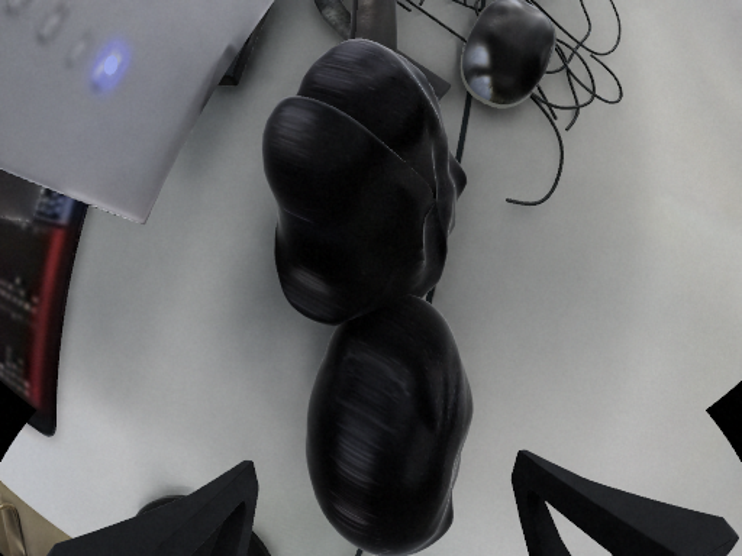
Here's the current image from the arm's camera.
In the end effector's frame, what is the left/right and up/down move toward the point at [18, 188]?

Slide 322 millimeters left and 116 millimeters up.

How big a vertical shift, in the gripper's frame, aims the gripper at the point at [15, 469]?

You need 134 millimeters down.

Measure the sideways offset of the point at [712, 378] from the jaws.

Close to 273 millimeters right.

